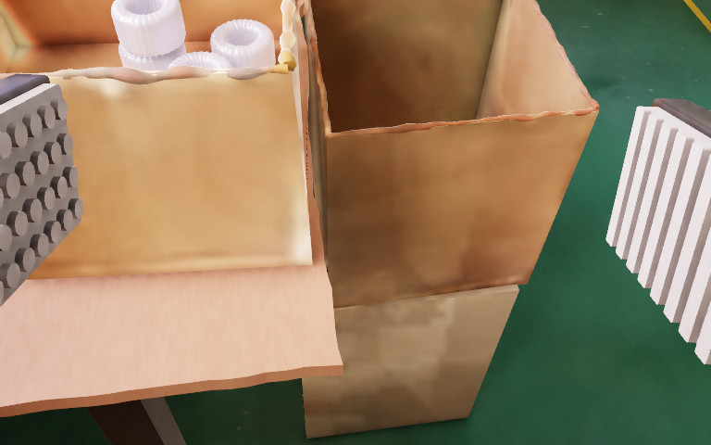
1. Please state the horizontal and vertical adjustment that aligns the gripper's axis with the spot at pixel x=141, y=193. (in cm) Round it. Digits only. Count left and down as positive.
15, 14
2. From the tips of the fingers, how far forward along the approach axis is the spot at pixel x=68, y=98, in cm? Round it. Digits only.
27
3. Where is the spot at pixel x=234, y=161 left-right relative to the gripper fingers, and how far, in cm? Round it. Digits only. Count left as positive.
8
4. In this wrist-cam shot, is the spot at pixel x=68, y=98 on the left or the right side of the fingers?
left
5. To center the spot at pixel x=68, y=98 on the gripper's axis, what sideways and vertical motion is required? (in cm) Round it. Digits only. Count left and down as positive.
17, 6
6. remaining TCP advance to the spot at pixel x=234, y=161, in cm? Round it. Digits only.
30
